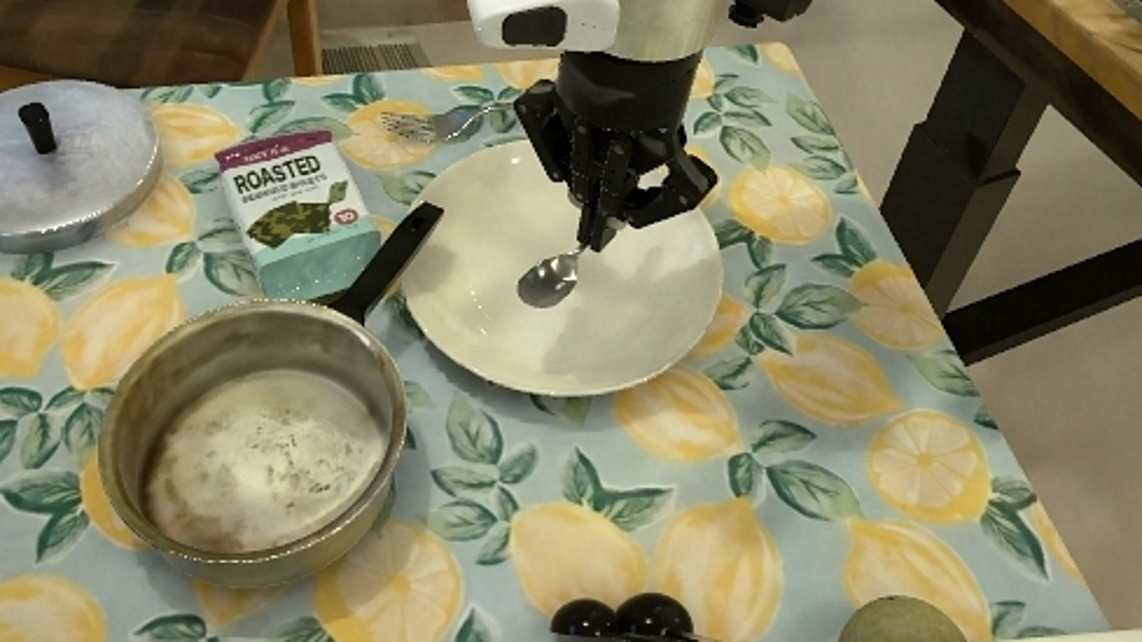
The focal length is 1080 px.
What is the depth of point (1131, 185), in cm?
194.4
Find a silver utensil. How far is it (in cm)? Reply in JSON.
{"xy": [540, 278], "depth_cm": 66.1}
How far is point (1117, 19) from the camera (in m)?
0.88
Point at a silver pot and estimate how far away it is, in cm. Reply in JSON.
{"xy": [283, 440], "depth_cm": 63.8}
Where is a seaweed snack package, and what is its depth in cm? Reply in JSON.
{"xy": [290, 197], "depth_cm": 72.3}
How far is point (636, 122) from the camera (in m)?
0.56
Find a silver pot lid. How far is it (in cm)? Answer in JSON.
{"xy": [96, 157], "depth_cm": 75.4}
